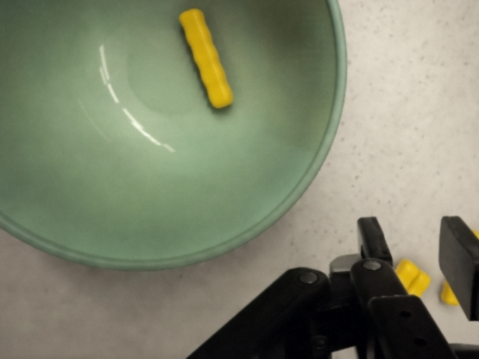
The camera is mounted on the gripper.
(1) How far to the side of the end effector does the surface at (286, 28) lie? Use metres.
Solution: Estimate: 0.050 metres left.
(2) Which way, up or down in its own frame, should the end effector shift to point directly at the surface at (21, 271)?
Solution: The gripper should go down.
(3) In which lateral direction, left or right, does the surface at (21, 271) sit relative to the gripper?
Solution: Hmm, left.
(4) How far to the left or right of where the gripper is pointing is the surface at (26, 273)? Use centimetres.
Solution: Around 21.0 centimetres left.
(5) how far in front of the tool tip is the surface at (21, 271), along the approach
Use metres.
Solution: Around 0.077 metres to go.
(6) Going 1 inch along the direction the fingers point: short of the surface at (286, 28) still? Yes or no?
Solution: Yes.
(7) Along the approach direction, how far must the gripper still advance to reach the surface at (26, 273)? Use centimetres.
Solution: Looks like 7.7 centimetres.
